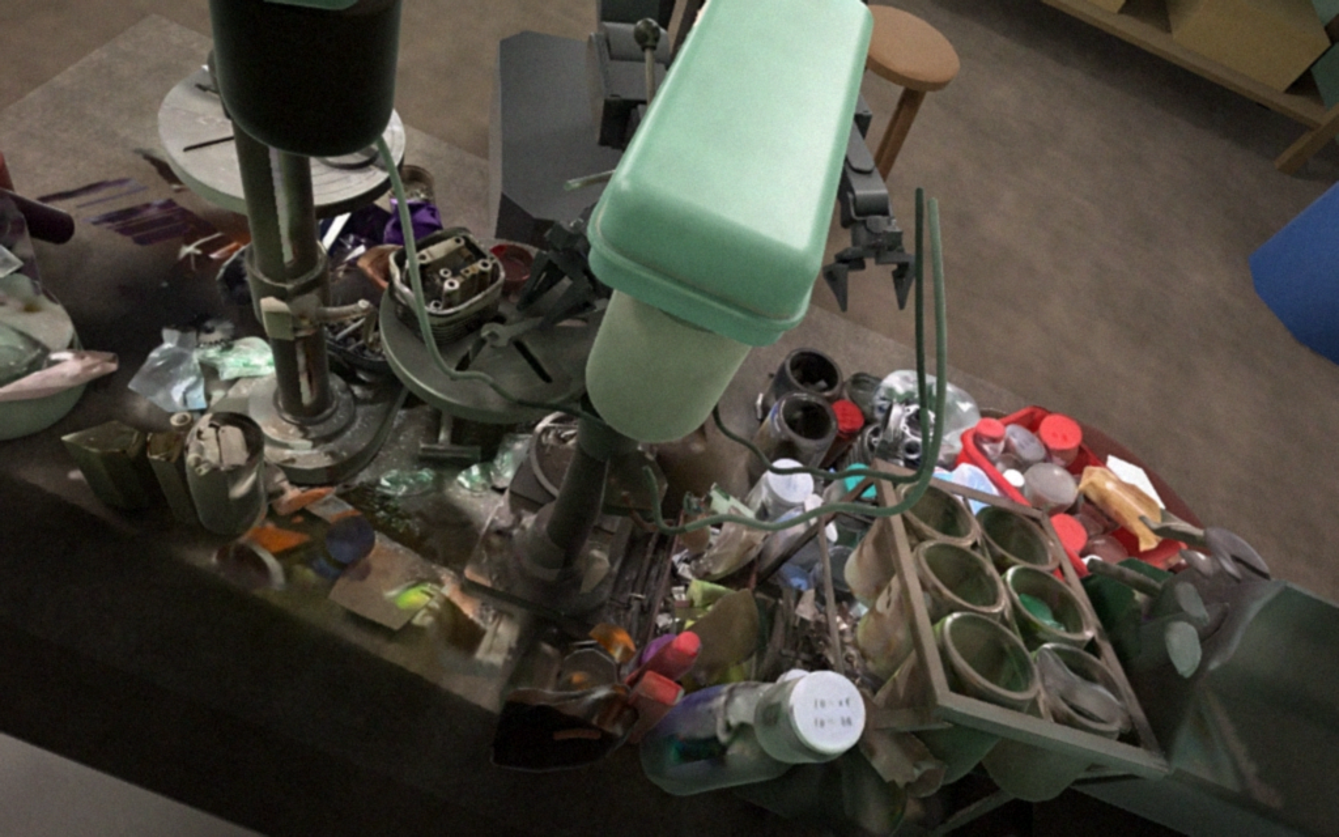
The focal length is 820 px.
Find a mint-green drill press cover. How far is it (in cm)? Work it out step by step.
Location: (727, 147)
Edges: (646, 113), (840, 172)
Size in pixels = √((840 - 646)² + (172 - 113)²) = 203 px
Physical size ≈ 16.1 cm
Distance = focal length × physical size / size in pixels = 820 × 16.1 / 203 = 65.0 cm
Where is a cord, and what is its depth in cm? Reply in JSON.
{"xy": [653, 483], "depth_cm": 92.6}
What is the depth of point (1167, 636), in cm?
89.3
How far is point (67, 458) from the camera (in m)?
1.304
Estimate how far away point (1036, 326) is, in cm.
219.5
